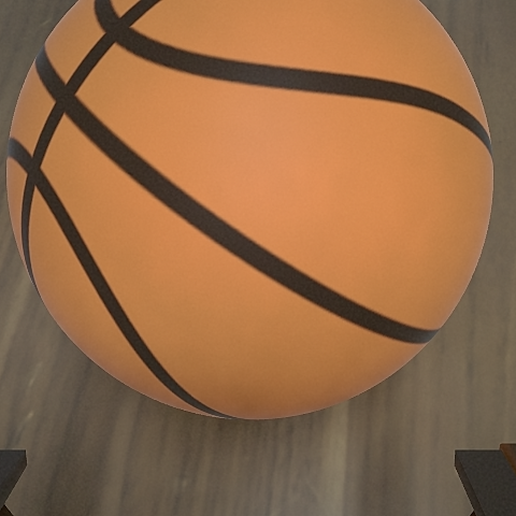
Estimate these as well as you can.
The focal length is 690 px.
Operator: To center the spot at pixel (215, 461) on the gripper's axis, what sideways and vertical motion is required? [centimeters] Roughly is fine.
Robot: You'd move 1 cm left and 4 cm down.
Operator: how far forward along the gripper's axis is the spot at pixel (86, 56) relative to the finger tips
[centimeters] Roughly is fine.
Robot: Around 2 cm to go.
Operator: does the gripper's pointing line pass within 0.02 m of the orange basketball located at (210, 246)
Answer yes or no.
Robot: No
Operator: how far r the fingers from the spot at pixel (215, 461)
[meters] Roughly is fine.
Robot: Looks like 0.08 m.
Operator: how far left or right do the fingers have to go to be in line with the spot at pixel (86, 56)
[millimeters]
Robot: Roughly 30 mm left.
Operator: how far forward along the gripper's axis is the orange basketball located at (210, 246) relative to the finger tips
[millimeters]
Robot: About 7 mm along the axis.
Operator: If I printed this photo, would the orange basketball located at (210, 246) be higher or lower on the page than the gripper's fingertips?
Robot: In the photo, the orange basketball located at (210, 246) appears higher than the gripper's fingertips.
